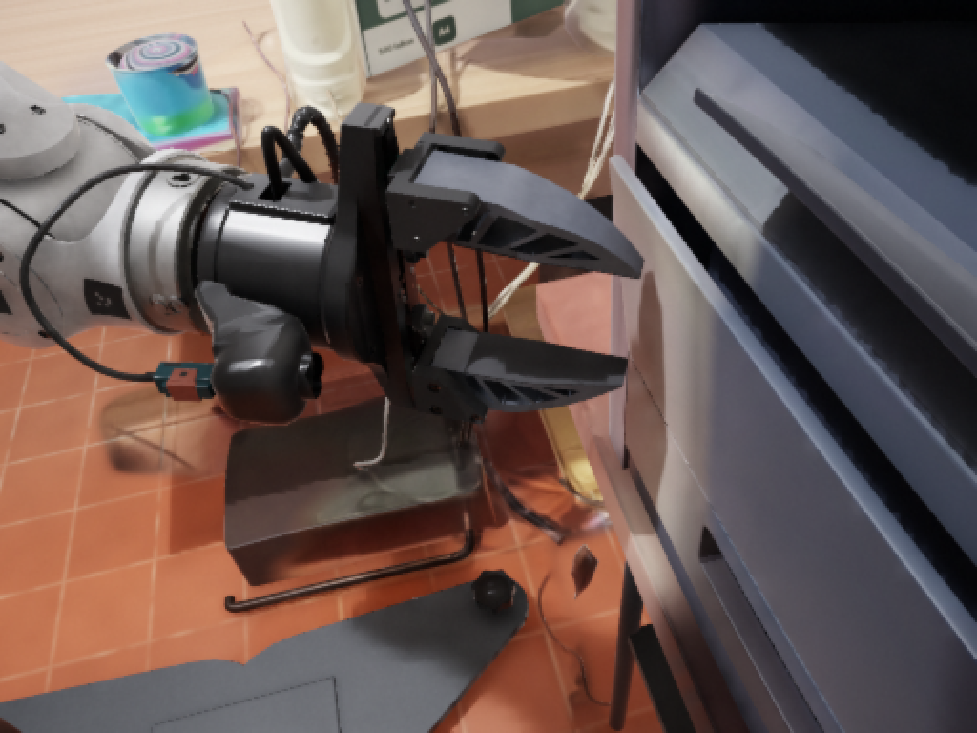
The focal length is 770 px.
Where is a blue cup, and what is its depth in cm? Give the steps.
Position in the image: (187, 98)
Edges: (147, 36), (172, 135)
Size in the image = √((172 − 147)² + (135 − 36)²) = 102 px
Real size ≈ 9.9 cm
Depth = focal length × real size ÷ size in the image = 770 × 9.9 ÷ 102 = 74.7 cm
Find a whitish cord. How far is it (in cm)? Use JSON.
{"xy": [590, 172], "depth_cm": 81.6}
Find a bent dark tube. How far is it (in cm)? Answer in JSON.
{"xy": [443, 560], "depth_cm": 125.5}
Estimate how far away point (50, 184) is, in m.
0.324
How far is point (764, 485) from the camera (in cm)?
24.0
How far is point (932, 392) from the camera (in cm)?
17.0
